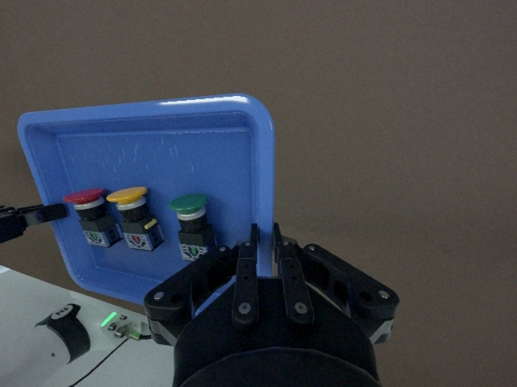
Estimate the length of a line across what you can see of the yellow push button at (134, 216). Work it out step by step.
Actual size ≈ 8.2 cm
Edges: (125, 188), (147, 251)
Apparent size = sqrt((147 - 125)^2 + (251 - 188)^2) = 67 px
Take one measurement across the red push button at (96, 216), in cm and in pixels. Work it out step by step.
Actual size ≈ 8.1 cm
Edges: (82, 191), (113, 244)
Apparent size = sqrt((113 - 82)^2 + (244 - 191)^2) = 61 px
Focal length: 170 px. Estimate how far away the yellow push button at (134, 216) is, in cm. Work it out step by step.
Depth = focal length * actual size / apparent size = 170 * 8.2 / 67 = 20.8 cm
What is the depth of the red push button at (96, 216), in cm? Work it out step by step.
Depth = focal length * actual size / apparent size = 170 * 8.1 / 61 = 22.6 cm
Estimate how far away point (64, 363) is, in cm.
37.2
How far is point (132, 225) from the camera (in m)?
0.201
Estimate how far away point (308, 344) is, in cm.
6.8
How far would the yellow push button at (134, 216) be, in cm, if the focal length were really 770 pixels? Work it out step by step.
Depth = focal length * actual size / apparent size = 770 * 8.2 / 67 = 94.2 cm
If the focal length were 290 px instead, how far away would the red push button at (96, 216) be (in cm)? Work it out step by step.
Depth = focal length * actual size / apparent size = 290 * 8.1 / 61 = 38.5 cm
